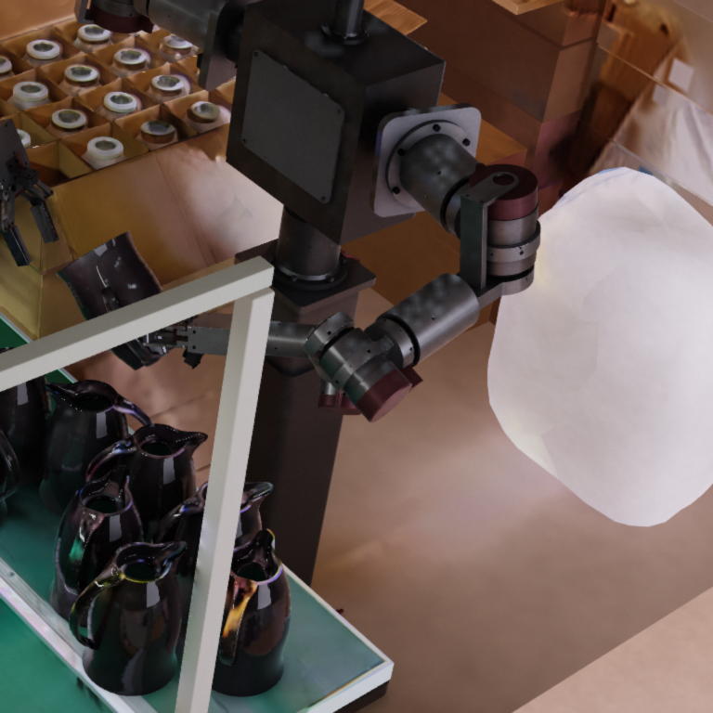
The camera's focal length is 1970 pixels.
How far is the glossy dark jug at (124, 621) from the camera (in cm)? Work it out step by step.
Real size ≈ 21.0 cm
Edge pixels: (120, 695), (130, 543)
Apparent size = √((130 - 120)² + (695 - 543)²) = 152 px
Depth = focal length · real size / apparent size = 1970 · 21.0 / 152 = 272.2 cm
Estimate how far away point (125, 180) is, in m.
3.227
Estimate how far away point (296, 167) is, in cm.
298.7
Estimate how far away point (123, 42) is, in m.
3.551
